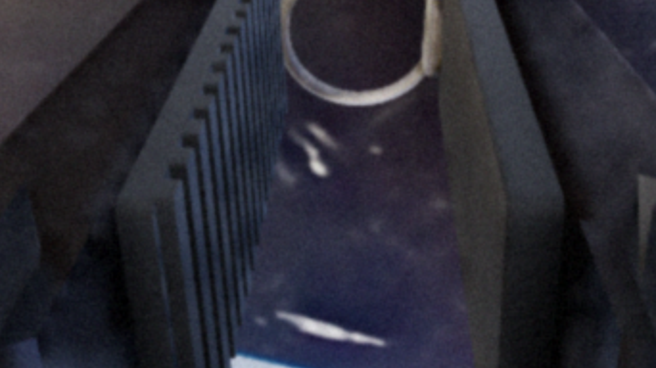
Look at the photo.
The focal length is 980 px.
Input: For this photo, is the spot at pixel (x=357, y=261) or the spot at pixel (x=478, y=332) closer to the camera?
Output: spot at pixel (x=478, y=332)
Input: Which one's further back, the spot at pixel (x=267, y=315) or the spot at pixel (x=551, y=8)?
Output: spot at pixel (x=267, y=315)
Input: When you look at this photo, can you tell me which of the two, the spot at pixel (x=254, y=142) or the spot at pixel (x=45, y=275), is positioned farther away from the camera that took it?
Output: spot at pixel (x=254, y=142)
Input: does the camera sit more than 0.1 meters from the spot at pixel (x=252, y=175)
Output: no
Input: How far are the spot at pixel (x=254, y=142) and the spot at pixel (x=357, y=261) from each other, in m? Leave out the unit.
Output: 0.083
